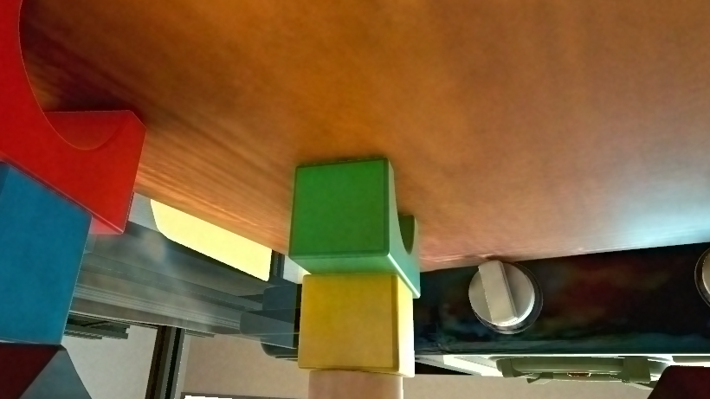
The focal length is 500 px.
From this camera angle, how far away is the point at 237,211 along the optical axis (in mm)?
199

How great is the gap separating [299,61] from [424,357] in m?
0.216

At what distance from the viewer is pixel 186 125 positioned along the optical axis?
0.134 metres

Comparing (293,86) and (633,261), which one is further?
(633,261)

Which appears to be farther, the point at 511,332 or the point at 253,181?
the point at 511,332

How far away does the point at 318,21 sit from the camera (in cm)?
9.6

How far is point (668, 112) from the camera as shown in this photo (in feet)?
0.411

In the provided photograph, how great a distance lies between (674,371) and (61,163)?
0.345ft

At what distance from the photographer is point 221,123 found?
0.437ft

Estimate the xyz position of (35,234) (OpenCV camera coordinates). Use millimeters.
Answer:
(-61, 6, 90)

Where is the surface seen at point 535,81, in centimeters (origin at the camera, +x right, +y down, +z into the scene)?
(4.0, -2.7, 11.4)

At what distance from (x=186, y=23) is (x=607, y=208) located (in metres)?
0.157

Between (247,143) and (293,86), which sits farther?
(247,143)

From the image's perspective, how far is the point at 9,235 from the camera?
8.4 cm

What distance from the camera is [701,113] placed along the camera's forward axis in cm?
12.6

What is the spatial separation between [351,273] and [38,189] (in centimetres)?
9.3

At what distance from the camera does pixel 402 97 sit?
0.395ft
